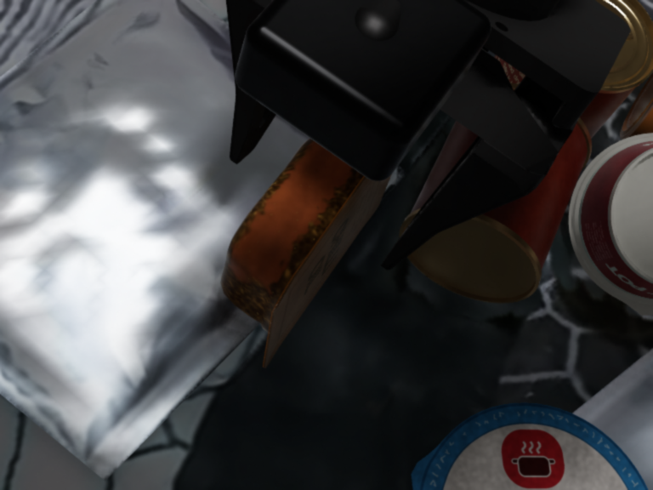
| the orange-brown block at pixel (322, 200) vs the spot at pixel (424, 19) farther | orange-brown block at pixel (322, 200) |
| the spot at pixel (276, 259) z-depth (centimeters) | 35.2 |
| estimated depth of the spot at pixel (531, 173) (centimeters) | 30.1 |
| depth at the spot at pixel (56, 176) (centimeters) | 38.5 |
